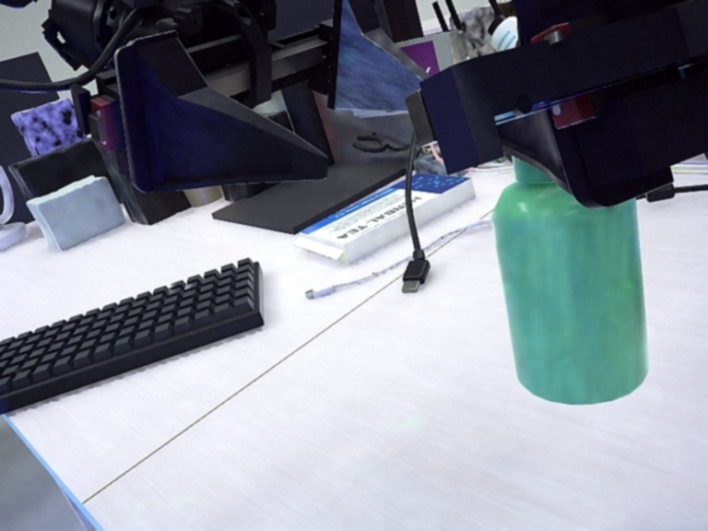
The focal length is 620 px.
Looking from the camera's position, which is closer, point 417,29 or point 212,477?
point 212,477

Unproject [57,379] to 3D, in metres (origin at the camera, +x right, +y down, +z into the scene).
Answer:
(-0.265, 0.102, 0.553)

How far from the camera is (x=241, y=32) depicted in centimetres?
28.1

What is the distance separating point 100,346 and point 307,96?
564 mm

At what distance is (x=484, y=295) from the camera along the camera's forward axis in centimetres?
49.9

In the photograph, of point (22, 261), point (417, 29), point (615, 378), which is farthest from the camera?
point (22, 261)

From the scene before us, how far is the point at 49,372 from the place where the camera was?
0.557 metres

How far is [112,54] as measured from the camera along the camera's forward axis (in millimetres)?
276

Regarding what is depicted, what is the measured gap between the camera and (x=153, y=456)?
42.9cm

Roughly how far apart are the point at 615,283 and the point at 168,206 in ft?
3.181

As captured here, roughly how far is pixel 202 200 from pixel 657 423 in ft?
2.921

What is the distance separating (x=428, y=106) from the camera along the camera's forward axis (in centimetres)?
10.9

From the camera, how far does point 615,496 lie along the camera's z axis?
0.288m

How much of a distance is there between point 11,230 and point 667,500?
4.306 feet

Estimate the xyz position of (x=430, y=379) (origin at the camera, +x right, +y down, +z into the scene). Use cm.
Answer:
(5.2, 7.7, 41.6)

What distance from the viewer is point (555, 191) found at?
0.643ft

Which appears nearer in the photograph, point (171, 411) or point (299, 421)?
point (299, 421)
